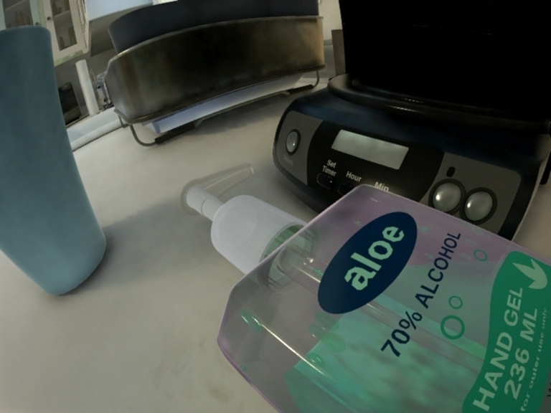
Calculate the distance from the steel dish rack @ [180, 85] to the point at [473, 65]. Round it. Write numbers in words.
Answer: Thirty centimetres.
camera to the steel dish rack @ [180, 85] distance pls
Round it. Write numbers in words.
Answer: Twenty-three centimetres.
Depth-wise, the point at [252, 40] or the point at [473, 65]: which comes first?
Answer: The point at [473, 65].
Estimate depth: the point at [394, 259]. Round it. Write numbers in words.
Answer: Five centimetres.
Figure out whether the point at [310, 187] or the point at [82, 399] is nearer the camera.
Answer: The point at [82, 399].
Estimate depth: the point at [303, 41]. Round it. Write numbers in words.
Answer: Twenty-nine centimetres.
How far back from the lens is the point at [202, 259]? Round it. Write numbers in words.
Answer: Twelve centimetres.
